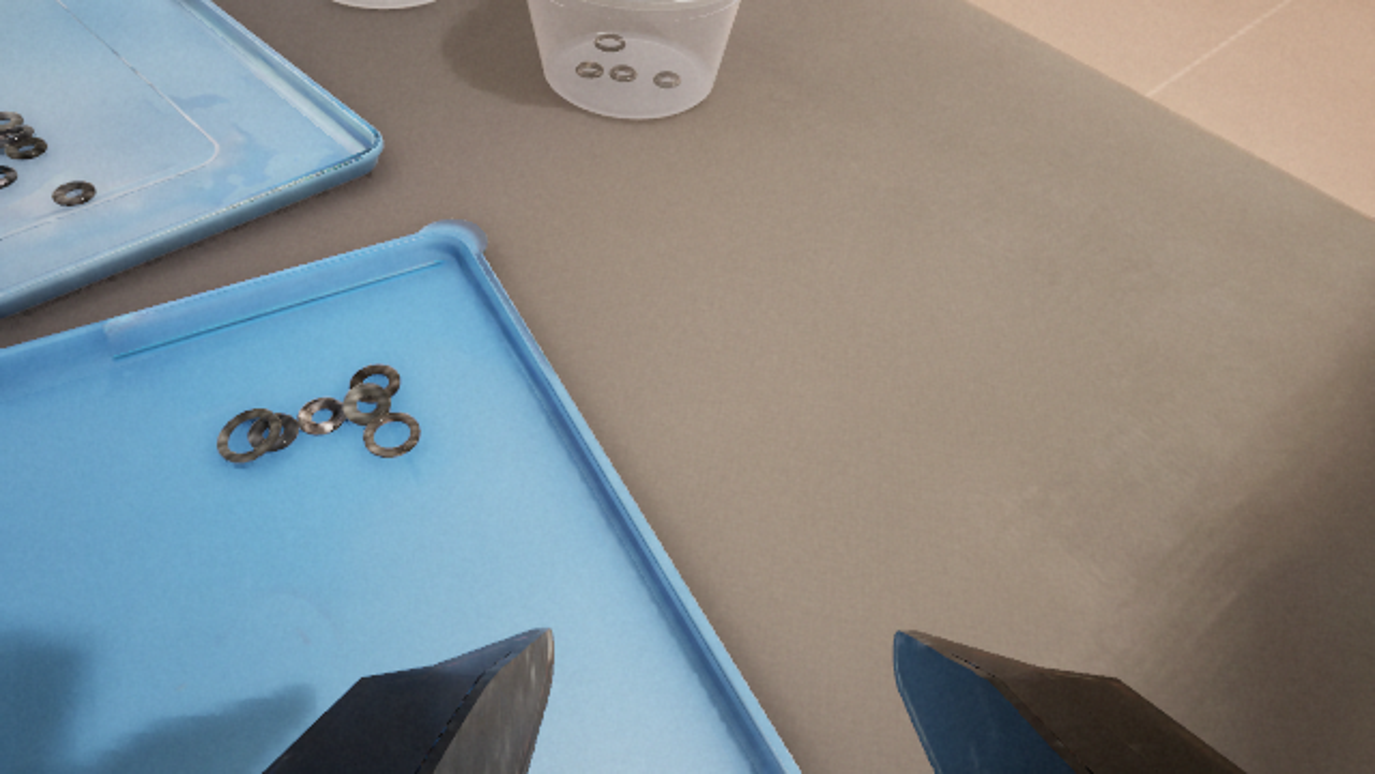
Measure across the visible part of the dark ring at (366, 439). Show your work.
Real size ≈ 1.7 cm
Edge pixels: (363, 435), (420, 435)
Apparent size = 420 − 363 = 57 px
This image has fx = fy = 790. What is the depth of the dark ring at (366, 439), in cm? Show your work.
Depth = focal length × real size ÷ apparent size = 790 × 1.7 ÷ 57 = 23.6 cm
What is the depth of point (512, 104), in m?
0.39
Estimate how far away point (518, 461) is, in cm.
25.2
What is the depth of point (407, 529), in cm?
23.4
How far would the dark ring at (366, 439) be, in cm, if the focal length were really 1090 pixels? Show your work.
Depth = focal length × real size ÷ apparent size = 1090 × 1.7 ÷ 57 = 32.5 cm
